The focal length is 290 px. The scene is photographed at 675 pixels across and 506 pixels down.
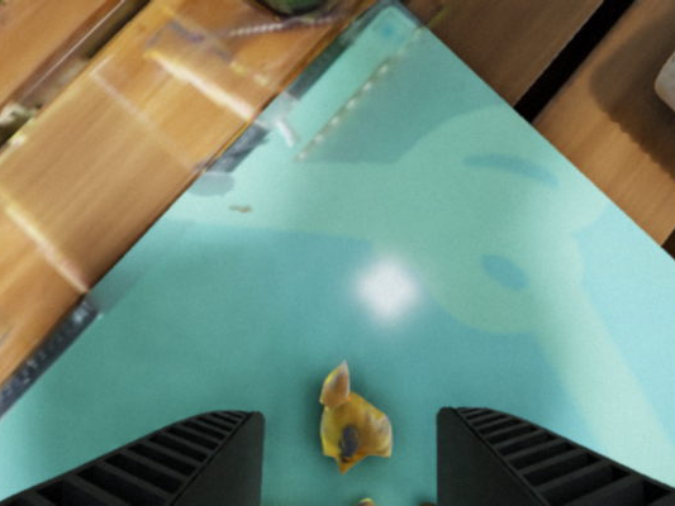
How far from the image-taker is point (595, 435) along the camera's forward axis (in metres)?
0.09

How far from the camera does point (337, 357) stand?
3.87 inches

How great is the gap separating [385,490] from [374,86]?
0.464 feet

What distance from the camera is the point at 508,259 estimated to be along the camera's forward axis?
3.90 inches

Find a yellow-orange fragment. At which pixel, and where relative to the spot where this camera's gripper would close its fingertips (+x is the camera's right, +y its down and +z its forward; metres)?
[350,428], offset (0.001, 0.004, 0.015)

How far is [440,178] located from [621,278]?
72 mm

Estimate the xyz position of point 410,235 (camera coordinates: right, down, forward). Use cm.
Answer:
(2.7, -0.6, 10.1)

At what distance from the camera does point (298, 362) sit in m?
0.10

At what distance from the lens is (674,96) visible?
96 millimetres

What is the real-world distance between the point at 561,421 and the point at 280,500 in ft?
0.32

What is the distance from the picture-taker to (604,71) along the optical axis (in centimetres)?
10.9

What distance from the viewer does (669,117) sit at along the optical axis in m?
0.11

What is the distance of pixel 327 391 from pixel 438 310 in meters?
0.05

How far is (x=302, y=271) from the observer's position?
10.2 cm

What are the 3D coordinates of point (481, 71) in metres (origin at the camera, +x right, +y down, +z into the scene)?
(0.057, -0.072, 0.111)
